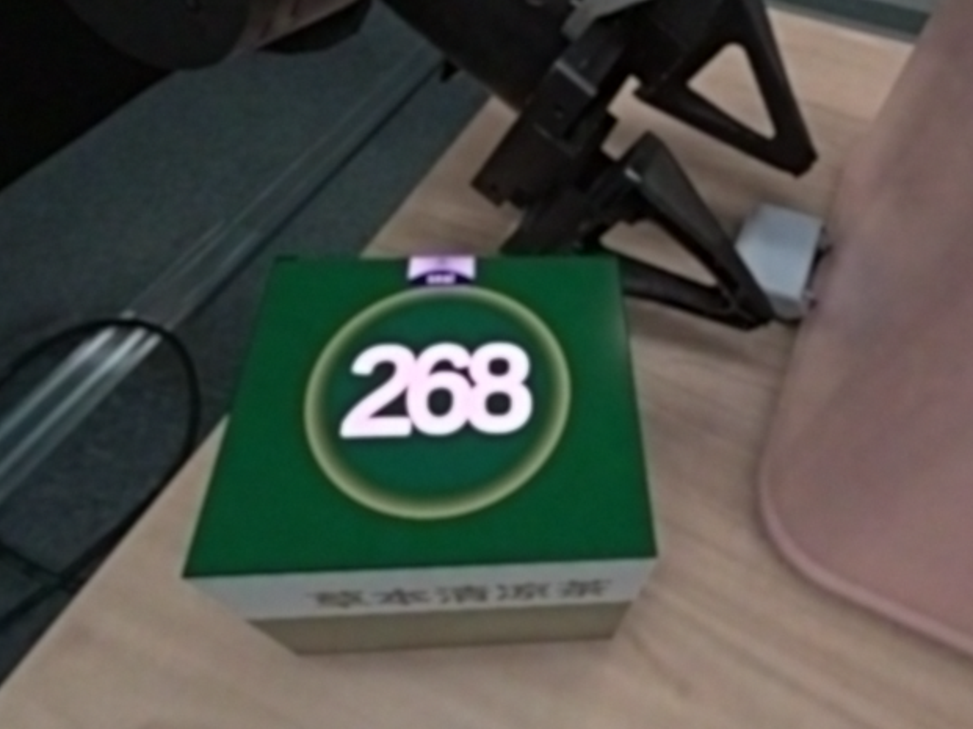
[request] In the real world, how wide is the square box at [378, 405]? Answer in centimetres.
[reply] 8.2 cm
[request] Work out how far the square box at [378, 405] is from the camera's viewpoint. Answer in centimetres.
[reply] 13.4 cm
